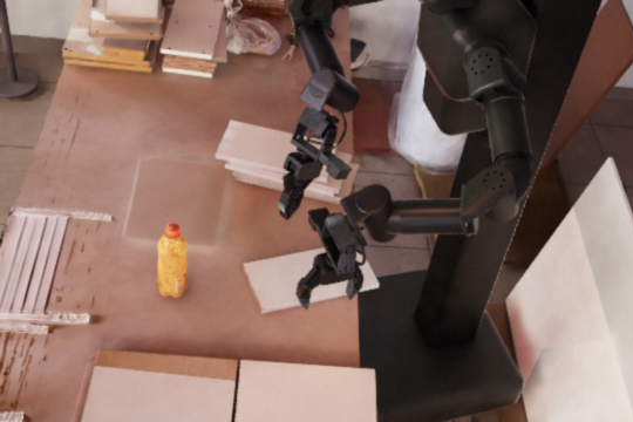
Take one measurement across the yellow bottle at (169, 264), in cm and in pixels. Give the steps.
Actual size ≈ 6.2 cm
Edge pixels: (158, 264), (187, 264)
Size in the image = 187 − 158 = 29 px
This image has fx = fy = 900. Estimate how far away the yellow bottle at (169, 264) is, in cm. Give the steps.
Distance from the camera = focal length × actual size / size in the image = 900 × 6.2 / 29 = 192.4 cm
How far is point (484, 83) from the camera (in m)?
1.952
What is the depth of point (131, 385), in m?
1.879
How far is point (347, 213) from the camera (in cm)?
188.0
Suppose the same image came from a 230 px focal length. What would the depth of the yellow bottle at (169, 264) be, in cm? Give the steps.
Distance from the camera = focal length × actual size / size in the image = 230 × 6.2 / 29 = 49.2 cm
